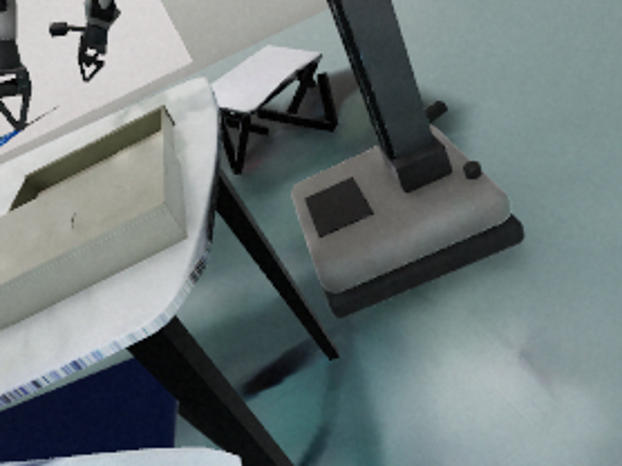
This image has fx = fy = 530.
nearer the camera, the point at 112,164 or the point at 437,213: the point at 112,164
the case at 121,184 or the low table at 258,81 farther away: the low table
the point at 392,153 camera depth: 130.1cm
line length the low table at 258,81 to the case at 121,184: 178.1cm
